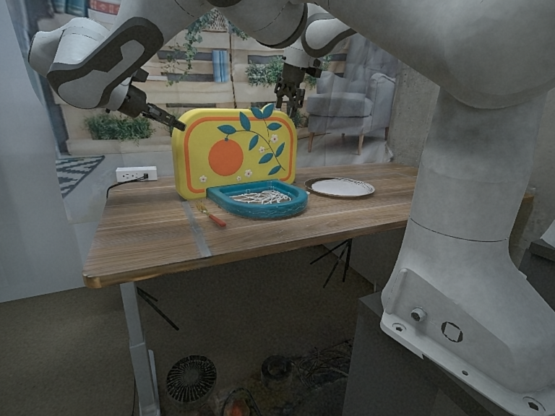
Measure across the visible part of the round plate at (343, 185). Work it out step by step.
Real size ~ 26.0 cm
Edge pixels: (304, 183), (375, 190)
Apparent size = sqrt((375 - 304)**2 + (190 - 183)**2) = 71 px
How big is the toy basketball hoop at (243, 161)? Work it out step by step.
Real size ~ 44.2 cm
Edge pixels: (173, 167), (296, 158)
Apparent size = sqrt((296 - 173)**2 + (167 - 158)**2) = 123 px
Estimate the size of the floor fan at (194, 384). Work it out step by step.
Real size ~ 20.7 cm
Edge pixels: (174, 364), (208, 399)
Apparent size = sqrt((208 - 174)**2 + (399 - 364)**2) = 49 px
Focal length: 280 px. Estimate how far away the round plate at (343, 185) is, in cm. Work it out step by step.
Depth = focal length * real size / apparent size = 280 * 26.0 / 71 = 102.5 cm
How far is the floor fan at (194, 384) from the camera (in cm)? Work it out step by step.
Depth = focal length * real size / apparent size = 280 * 20.7 / 49 = 118.3 cm
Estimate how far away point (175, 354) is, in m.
1.377
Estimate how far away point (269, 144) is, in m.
0.976
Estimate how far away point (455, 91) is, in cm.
26.0
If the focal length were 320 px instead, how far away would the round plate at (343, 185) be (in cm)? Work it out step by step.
Depth = focal length * real size / apparent size = 320 * 26.0 / 71 = 117.2 cm
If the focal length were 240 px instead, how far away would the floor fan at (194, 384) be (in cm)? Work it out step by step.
Depth = focal length * real size / apparent size = 240 * 20.7 / 49 = 101.4 cm
